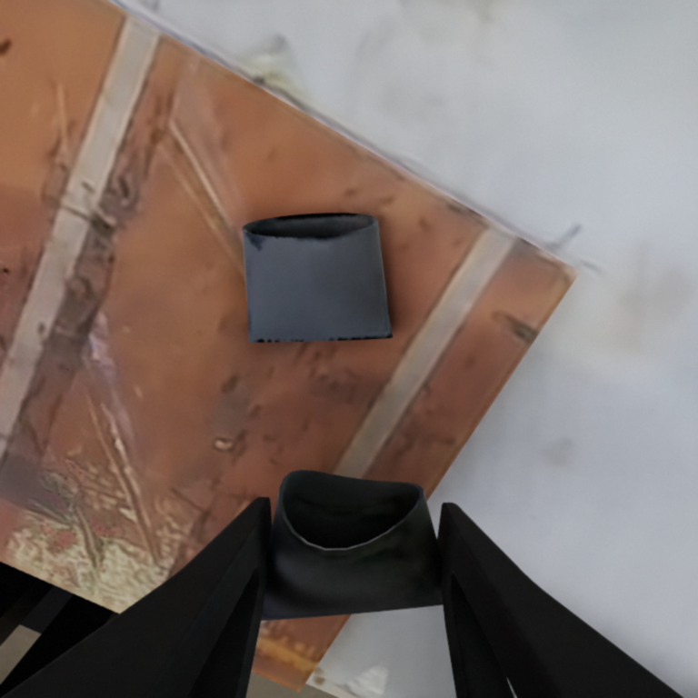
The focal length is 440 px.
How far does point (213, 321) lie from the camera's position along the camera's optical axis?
134 mm

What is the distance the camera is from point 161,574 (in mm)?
156

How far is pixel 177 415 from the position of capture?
0.465 feet

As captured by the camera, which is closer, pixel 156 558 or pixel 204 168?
pixel 204 168

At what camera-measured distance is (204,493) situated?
14.8 cm

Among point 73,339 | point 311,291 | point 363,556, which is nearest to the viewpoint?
point 363,556

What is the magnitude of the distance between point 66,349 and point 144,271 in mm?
36

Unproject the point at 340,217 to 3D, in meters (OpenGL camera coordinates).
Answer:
(-0.002, 0.037, -0.124)

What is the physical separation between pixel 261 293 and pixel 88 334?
6.1 centimetres

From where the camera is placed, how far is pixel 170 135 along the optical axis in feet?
0.401

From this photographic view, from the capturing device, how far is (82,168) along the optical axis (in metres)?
0.125

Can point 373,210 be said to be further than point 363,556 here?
Yes

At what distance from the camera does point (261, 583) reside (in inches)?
3.75

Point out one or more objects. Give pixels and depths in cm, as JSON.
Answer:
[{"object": "black sleeve", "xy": [327, 537], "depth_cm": 10.5}, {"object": "dark sleeve", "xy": [293, 284], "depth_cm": 11.2}]

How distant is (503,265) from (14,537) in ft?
0.612

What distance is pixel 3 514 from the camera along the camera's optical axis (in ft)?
0.499

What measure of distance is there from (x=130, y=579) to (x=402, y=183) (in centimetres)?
16.1

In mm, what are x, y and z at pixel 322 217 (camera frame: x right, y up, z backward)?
(-8, 37, -124)
